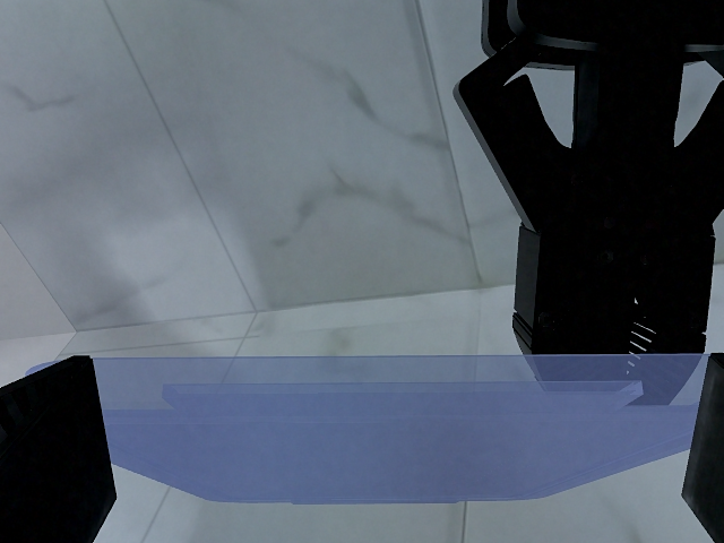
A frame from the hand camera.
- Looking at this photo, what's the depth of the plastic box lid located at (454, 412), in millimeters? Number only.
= 111
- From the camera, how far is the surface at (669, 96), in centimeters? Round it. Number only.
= 18
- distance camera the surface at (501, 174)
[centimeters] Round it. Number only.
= 19
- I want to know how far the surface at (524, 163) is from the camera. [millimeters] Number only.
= 190
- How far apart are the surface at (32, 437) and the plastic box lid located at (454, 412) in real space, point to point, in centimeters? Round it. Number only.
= 7
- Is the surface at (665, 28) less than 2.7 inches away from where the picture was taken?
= no
